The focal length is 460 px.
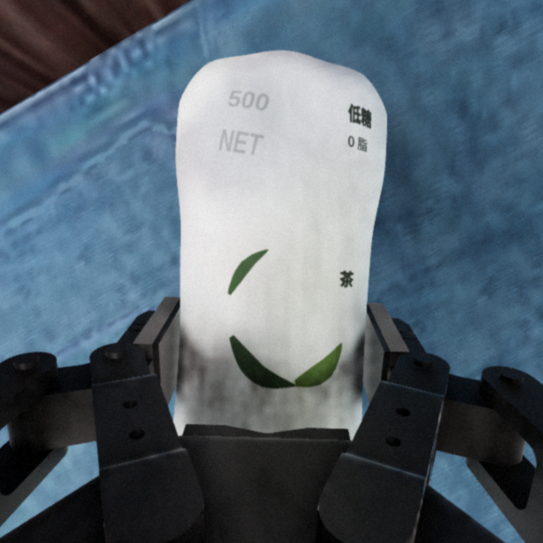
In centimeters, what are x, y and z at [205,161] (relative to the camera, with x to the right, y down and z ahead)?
(-1.7, -2.9, 12.1)

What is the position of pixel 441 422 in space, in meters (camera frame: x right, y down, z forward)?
(0.039, 0.035, 0.105)

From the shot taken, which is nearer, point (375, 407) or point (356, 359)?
point (375, 407)

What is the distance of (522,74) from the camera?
19.8cm

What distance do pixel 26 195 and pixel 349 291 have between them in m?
0.17

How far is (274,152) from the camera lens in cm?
11.4

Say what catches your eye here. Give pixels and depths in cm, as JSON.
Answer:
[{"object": "white bottle", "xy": [291, 221], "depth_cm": 11.6}]

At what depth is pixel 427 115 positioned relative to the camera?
0.20 metres

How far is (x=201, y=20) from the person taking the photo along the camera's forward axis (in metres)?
0.21

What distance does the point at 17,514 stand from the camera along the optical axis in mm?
231

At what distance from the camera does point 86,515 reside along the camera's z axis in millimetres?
66

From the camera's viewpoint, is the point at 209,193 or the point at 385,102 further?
the point at 385,102

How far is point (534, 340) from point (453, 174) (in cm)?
8.4

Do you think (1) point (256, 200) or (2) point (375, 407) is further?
(1) point (256, 200)

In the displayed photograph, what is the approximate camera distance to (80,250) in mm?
220

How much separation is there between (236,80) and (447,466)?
0.628 feet

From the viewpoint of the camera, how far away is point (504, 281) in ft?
0.68

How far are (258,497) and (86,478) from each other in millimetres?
192
